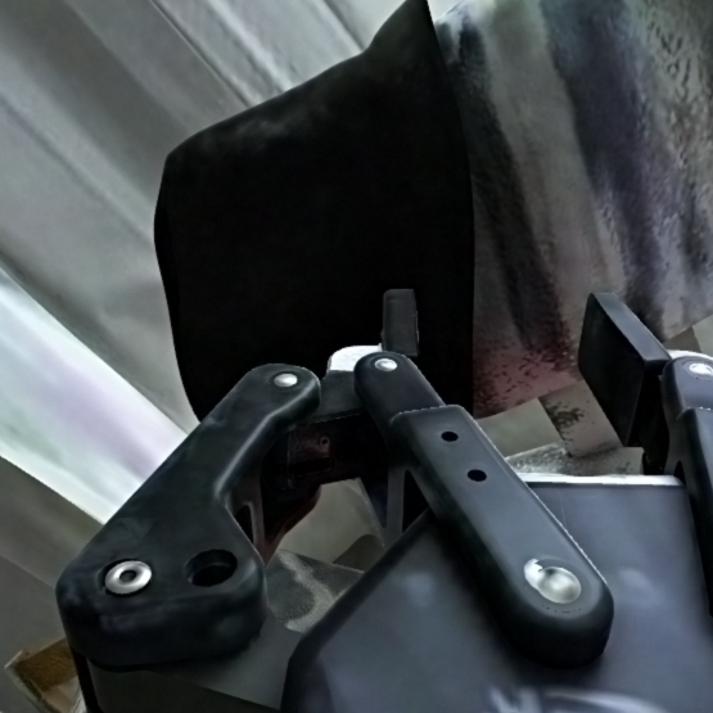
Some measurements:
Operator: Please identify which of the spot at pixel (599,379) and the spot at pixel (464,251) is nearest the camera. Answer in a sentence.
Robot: For the spot at pixel (599,379) versus the spot at pixel (464,251), closer to the camera is the spot at pixel (599,379).
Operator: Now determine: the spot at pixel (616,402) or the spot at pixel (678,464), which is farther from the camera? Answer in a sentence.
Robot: Between the spot at pixel (616,402) and the spot at pixel (678,464), the one lying at greater depth is the spot at pixel (616,402).
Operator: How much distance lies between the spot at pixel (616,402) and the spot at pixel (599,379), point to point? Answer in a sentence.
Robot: The distance of the spot at pixel (616,402) from the spot at pixel (599,379) is about 1.0 centimetres.
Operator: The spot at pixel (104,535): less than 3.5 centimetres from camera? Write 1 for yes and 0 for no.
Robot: 0
